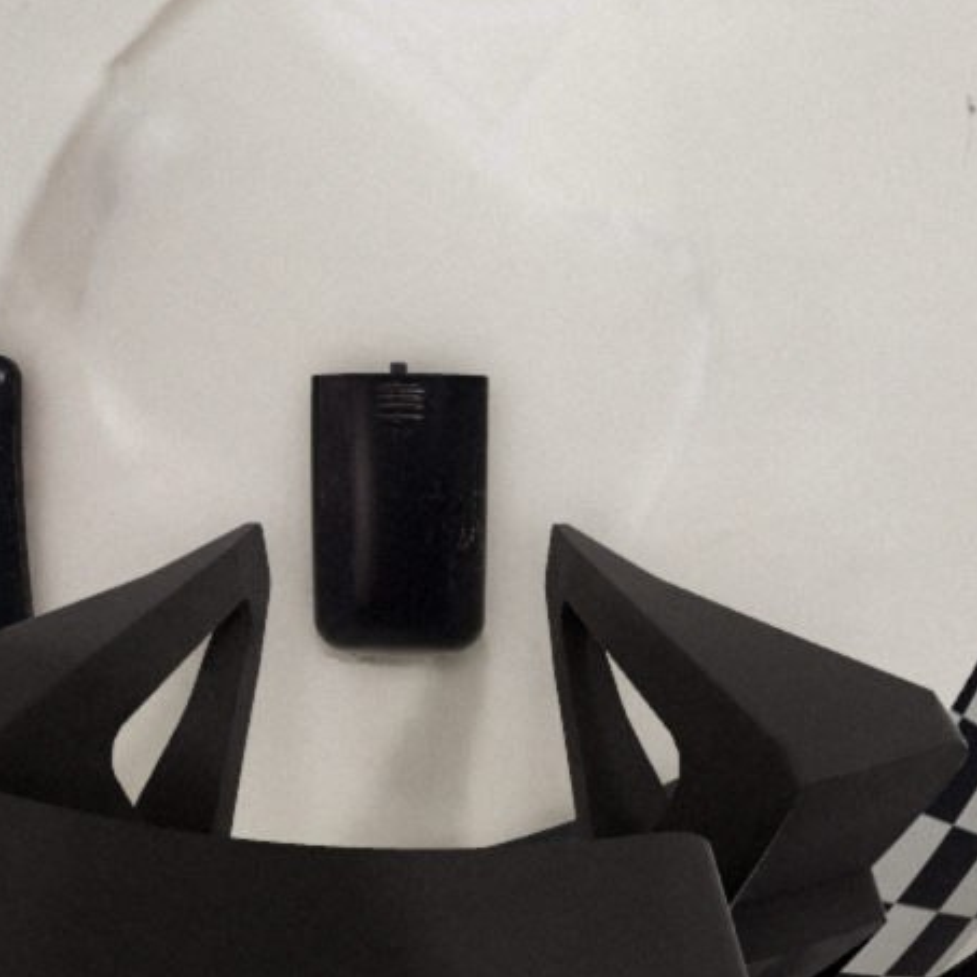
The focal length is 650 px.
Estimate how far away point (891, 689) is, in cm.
4.2
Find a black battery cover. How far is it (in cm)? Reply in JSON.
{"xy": [372, 490], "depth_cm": 12.7}
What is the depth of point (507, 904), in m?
0.03
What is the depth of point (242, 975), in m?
0.03
